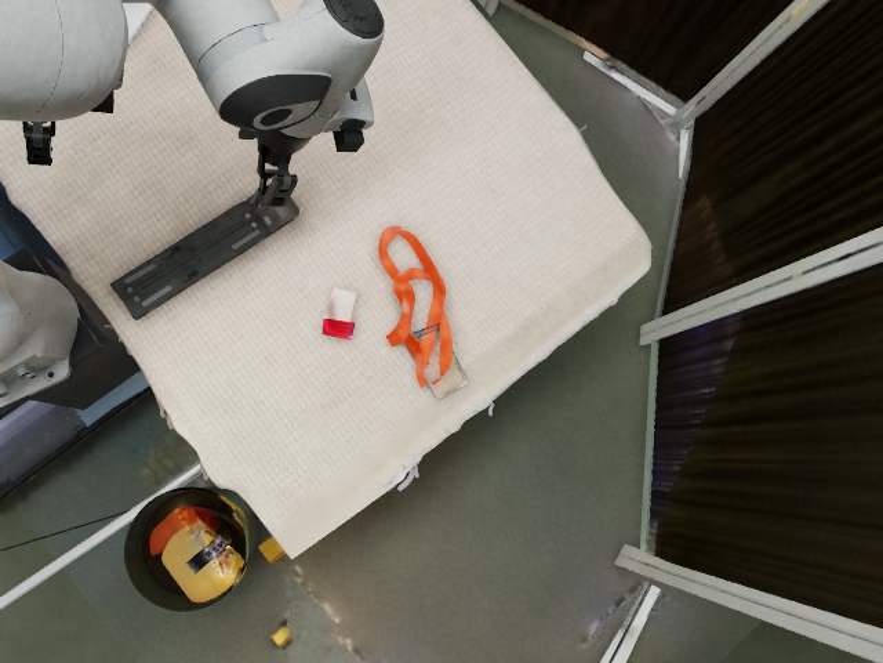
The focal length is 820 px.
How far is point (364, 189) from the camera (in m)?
1.219
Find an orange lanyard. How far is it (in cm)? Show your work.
Pixel: (446, 357)
Edge pixels: (405, 230), (425, 386)
Span in pixels = sqrt((425 - 405)**2 + (386 - 230)**2) = 157 px
Actual span ~ 23.0 cm
Distance = focal length * actual span / span in pixels = 820 * 23.0 / 157 = 120.1 cm
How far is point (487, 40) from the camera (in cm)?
128.1
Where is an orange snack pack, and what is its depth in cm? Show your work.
Pixel: (181, 514)
Edge pixels: (150, 538), (212, 513)
Span in pixels = sqrt((212 - 150)**2 + (538 - 513)**2) = 67 px
Actual span ~ 12.1 cm
Distance = focal length * actual span / span in pixels = 820 * 12.1 / 67 = 148.1 cm
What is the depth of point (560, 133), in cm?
127.5
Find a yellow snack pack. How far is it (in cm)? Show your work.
Pixel: (197, 557)
Edge pixels: (177, 582), (224, 540)
Span in pixels = sqrt((224 - 177)**2 + (582 - 540)**2) = 63 px
Actual span ~ 11.4 cm
Distance = focal length * actual span / span in pixels = 820 * 11.4 / 63 = 148.4 cm
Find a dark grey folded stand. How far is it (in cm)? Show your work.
Pixel: (206, 250)
Edge pixels: (194, 230), (218, 269)
Span in pixels = sqrt((218 - 194)**2 + (269 - 230)**2) = 46 px
Actual span ~ 6.4 cm
Distance = focal length * actual span / span in pixels = 820 * 6.4 / 46 = 114.1 cm
